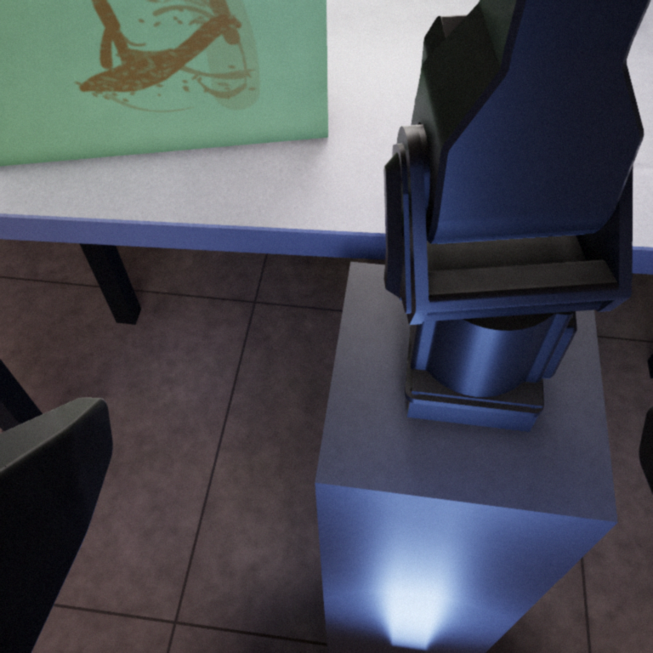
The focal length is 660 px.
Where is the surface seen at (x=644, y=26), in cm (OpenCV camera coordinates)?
(25.5, -24.1, 53.3)

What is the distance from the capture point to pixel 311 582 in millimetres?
1010

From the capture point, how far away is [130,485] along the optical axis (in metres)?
1.105

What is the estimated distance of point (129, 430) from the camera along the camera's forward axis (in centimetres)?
116.3

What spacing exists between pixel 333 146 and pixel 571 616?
83.8 centimetres

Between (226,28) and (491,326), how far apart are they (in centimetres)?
24.2

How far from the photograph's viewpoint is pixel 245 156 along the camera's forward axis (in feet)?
1.472

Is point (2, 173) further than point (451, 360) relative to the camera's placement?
Yes

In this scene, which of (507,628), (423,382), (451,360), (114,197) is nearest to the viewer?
(451,360)

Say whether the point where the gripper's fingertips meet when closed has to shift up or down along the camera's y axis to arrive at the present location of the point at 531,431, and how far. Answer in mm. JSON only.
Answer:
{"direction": "down", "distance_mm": 35}

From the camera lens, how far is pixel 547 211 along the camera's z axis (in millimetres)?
241

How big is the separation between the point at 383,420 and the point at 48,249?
1263 millimetres

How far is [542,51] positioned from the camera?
19.5cm

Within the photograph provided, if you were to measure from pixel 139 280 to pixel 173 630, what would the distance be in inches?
26.95

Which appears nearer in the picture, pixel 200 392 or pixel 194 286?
pixel 200 392

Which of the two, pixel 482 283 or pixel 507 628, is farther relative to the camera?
pixel 507 628

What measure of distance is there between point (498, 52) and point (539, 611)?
966 mm

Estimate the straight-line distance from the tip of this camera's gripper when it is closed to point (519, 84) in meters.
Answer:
0.140

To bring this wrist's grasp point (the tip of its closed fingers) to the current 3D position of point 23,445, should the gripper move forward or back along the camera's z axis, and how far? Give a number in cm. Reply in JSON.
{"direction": "back", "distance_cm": 2.3}

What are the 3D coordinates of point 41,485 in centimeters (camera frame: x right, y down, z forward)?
(-3.7, 2.1, 8.6)

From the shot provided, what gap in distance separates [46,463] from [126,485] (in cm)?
108.8

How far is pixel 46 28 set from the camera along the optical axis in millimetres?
372

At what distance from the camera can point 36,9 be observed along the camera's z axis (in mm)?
363

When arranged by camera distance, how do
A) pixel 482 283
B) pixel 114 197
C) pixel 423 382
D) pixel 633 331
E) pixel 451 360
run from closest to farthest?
pixel 482 283 → pixel 451 360 → pixel 423 382 → pixel 114 197 → pixel 633 331

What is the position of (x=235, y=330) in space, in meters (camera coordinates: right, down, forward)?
(-0.177, 0.007, 1.284)

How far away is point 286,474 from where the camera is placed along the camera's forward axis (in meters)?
1.112

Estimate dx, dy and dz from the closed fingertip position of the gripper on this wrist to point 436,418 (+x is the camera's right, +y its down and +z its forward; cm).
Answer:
(4.7, 2.9, 22.4)
